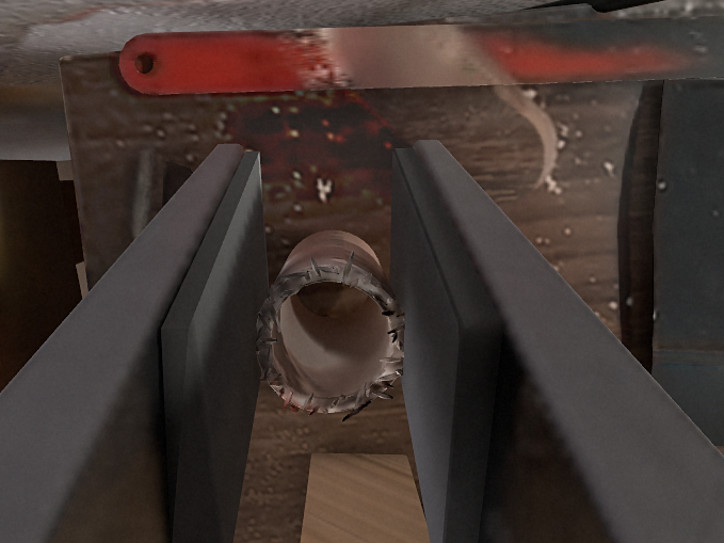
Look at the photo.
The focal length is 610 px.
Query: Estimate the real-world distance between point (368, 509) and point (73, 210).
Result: 25.7 centimeters.
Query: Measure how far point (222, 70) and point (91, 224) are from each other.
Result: 4.3 centimeters.
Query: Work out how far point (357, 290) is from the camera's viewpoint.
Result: 13.3 centimeters.
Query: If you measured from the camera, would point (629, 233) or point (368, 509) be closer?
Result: Point (368, 509).
